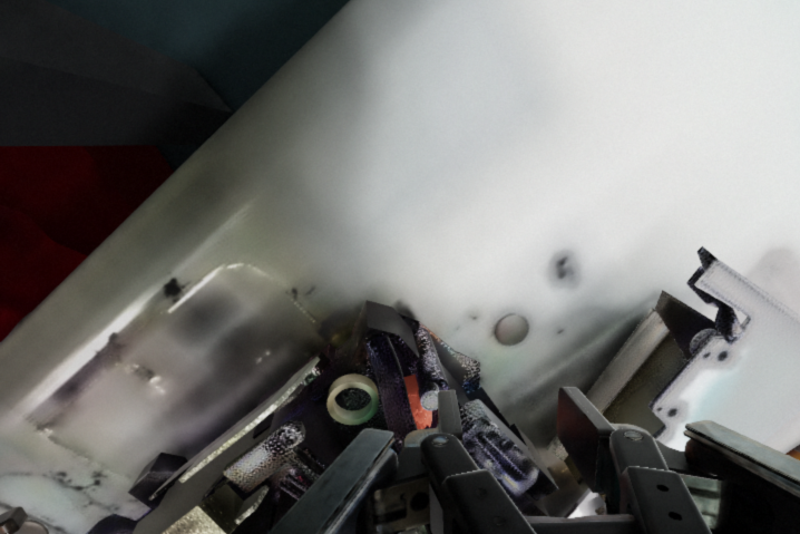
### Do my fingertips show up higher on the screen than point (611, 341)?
No.

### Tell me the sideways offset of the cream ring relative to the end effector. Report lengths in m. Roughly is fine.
About 0.08 m left.

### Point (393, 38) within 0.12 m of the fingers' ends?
No

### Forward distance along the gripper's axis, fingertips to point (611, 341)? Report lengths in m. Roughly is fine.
Point (611, 341): 0.18 m.

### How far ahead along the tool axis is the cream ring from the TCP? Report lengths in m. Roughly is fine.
0.09 m more.

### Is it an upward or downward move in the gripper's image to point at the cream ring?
Head down to aim at the cream ring.

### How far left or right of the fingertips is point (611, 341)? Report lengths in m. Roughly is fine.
0.13 m right, approximately.

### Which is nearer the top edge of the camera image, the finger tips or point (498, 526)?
The finger tips are nearer the top of the camera image than point (498, 526).

